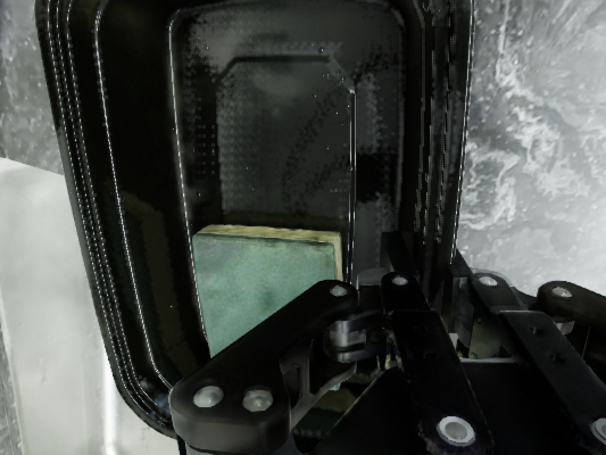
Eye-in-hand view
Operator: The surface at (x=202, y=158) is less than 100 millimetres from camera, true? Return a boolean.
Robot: False
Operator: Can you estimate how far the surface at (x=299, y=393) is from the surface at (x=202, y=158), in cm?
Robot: 13.7
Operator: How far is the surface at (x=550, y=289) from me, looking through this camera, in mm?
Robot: 118
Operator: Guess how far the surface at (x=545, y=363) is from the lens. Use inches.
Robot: 3.3
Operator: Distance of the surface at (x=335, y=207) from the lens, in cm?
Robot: 19.7
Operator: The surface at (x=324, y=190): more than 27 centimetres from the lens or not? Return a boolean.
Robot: False
